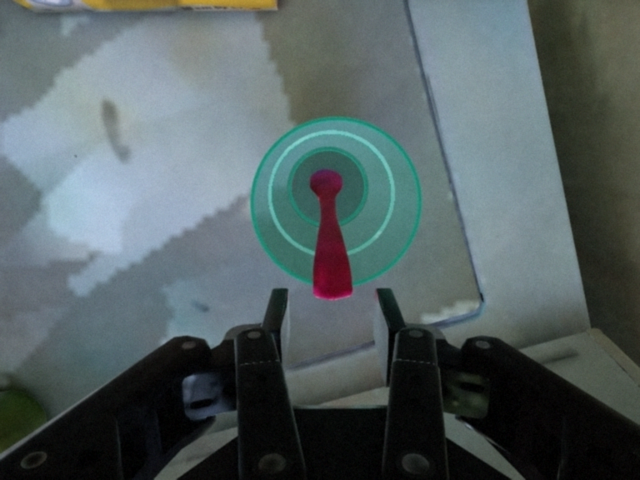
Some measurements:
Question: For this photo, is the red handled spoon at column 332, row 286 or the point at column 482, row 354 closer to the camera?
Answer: point at column 482, row 354

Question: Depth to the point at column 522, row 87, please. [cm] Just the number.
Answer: 35.0

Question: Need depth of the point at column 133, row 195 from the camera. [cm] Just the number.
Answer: 35.8

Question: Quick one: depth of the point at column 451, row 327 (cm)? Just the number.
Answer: 38.5

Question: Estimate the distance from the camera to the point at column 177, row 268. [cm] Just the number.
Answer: 37.0

